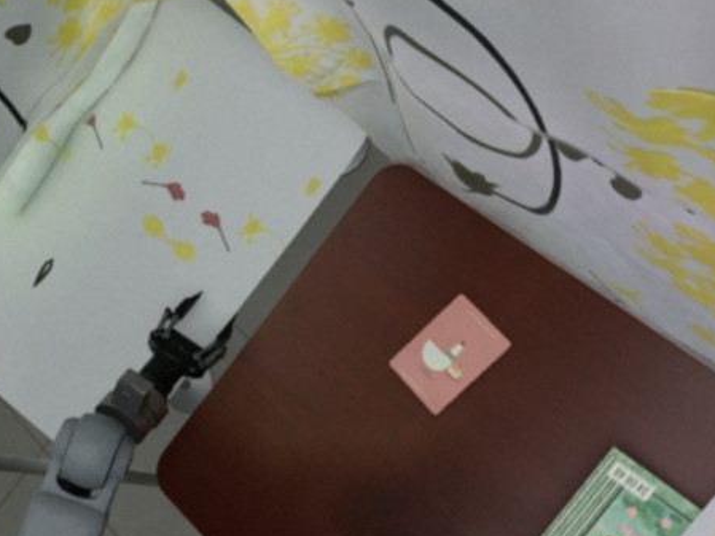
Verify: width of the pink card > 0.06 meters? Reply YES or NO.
YES
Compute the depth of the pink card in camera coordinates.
It's roughly 1.131 meters from the lens.
